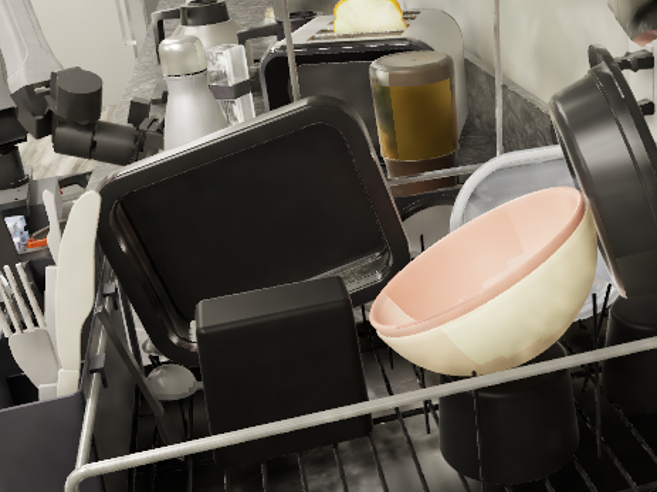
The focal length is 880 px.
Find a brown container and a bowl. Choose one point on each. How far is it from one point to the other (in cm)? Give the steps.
Brown container: at (427, 131), depth ≈ 93.4 cm
Bowl: at (453, 285), depth ≈ 58.6 cm
Offset across the image ≈ 11.5 cm
Depth offset = 93.4 − 58.6 = 34.8 cm
Distance = √(offset across the image² + depth offset²) = √(11.5² + 34.8²) = 36.7 cm
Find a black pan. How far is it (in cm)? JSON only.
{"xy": [639, 190], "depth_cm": 48.9}
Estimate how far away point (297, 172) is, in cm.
64.9
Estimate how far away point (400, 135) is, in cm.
93.6
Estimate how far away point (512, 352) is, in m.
0.477
